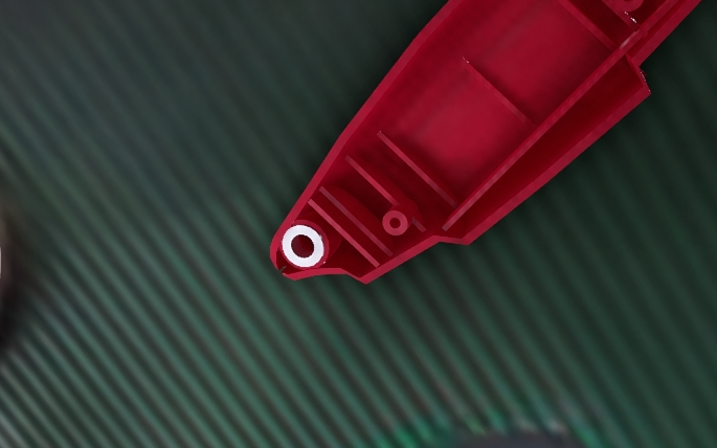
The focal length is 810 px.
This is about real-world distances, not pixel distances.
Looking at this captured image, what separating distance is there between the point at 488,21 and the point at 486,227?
0.045 metres

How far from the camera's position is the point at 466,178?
19.3 cm

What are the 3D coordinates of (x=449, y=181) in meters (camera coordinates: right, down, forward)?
(0.022, -0.010, 0.195)

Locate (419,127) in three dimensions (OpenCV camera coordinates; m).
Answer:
(0.014, -0.023, 0.194)

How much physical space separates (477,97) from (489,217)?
30 millimetres

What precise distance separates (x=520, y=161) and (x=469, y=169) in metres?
0.013

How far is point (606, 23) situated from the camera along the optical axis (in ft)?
0.572

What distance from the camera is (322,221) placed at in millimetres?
195

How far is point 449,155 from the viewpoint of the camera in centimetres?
19.4

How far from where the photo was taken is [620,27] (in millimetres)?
172

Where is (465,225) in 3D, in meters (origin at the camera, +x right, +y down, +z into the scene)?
(0.025, 0.000, 0.188)

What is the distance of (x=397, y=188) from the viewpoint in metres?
0.196

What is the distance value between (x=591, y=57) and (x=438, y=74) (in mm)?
34

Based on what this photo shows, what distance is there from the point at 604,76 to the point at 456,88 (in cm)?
3.3

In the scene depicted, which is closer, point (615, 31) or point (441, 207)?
point (615, 31)

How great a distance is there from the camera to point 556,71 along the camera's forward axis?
0.596ft

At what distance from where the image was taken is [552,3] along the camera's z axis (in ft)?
0.582

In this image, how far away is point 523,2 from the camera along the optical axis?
178 mm
